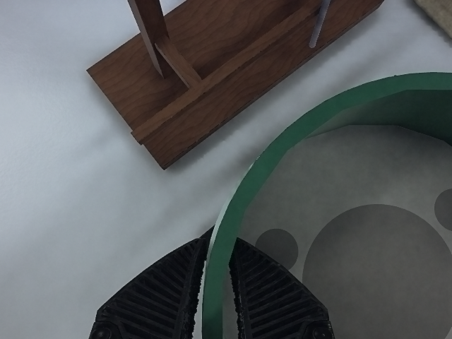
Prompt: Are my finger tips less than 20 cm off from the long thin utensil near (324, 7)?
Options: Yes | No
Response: Yes

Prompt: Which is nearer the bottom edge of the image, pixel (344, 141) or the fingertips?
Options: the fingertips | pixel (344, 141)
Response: the fingertips

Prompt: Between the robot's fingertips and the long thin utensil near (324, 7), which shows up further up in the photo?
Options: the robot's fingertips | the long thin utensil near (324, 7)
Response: the long thin utensil near (324, 7)

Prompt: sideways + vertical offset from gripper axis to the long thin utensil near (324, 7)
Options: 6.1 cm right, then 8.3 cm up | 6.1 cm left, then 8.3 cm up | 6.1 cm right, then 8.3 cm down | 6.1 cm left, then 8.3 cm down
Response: 6.1 cm right, then 8.3 cm up

